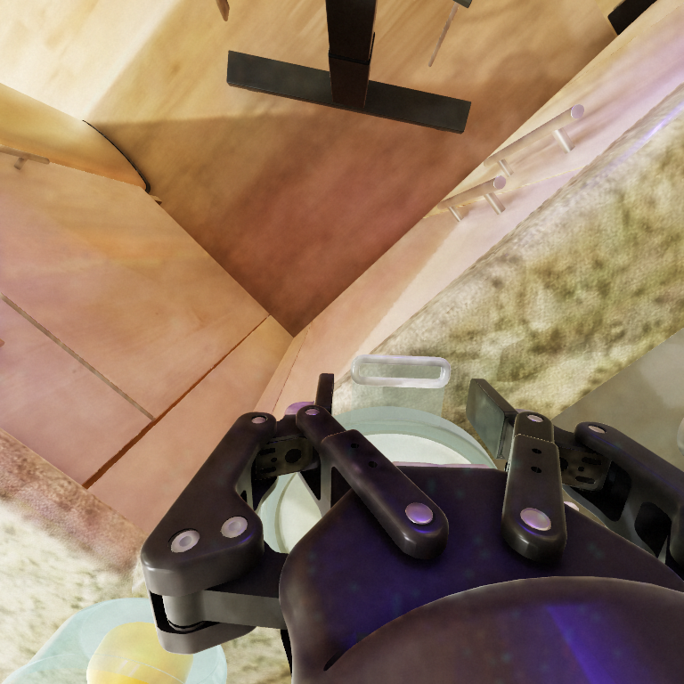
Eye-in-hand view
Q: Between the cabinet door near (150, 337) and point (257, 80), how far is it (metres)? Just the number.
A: 0.716
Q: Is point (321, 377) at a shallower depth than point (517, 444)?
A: No.
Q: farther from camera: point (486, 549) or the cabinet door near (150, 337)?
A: cabinet door near (150, 337)
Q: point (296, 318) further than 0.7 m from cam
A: Yes.
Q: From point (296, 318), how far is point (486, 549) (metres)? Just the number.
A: 0.998
